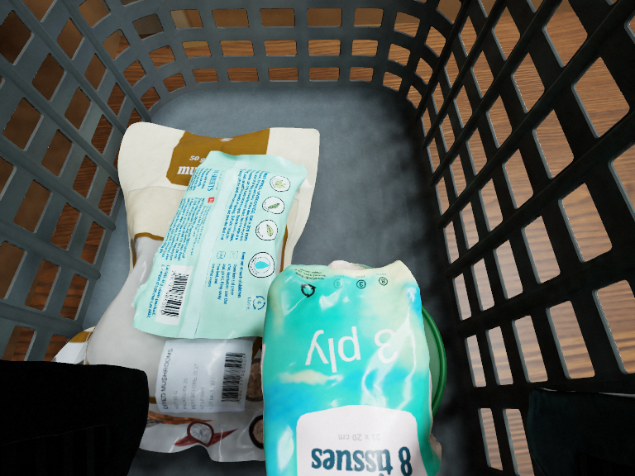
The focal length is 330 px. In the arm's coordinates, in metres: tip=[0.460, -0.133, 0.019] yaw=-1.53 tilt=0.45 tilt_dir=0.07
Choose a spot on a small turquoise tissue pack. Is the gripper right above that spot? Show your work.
Small turquoise tissue pack: at (327, 376)
Going straight down, the gripper lands at: (334, 406)
Offset right in the image: about -0.002 m
Offset up in the image: about 0.008 m
Image right, in the arm's axes = (cos(yaw), sin(yaw)) = (cos(-1.53), sin(-1.53)) = (0.041, -0.999)
Image up, in the arm's axes = (-sin(yaw), cos(yaw)) = (0.999, 0.041)
Move = offset right * image right + offset up * image up = -0.002 * (0.041, -0.999) + 0.008 * (0.999, 0.041) = (0.008, 0.002) m
Target = tip + move = (0.460, -0.133) + (0.008, 0.002) = (0.468, -0.131) m
Distance to move = sqrt(0.008^2 + 0.002^2) = 0.008 m
Lined up (within 0.02 m)? 0.008 < 0.02, so yes
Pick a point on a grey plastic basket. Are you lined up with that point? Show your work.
Grey plastic basket: at (389, 173)
Going straight down, the gripper lands at: (334, 406)
Offset right in the image: about 0.053 m
Offset up in the image: about 0.169 m
Image right, in the arm's axes = (cos(yaw), sin(yaw)) = (cos(-1.53), sin(-1.53)) = (0.041, -0.999)
Image up, in the arm's axes = (-sin(yaw), cos(yaw)) = (0.999, 0.041)
Move = offset right * image right + offset up * image up = 0.053 * (0.041, -0.999) + 0.169 * (0.999, 0.041) = (0.171, -0.046) m
Target = tip + move = (0.460, -0.133) + (0.171, -0.046) = (0.631, -0.179) m
Distance to move = sqrt(0.171^2 + (-0.046)^2) = 0.177 m
Lined up (within 0.02 m)? 0.177 >= 0.02, so no
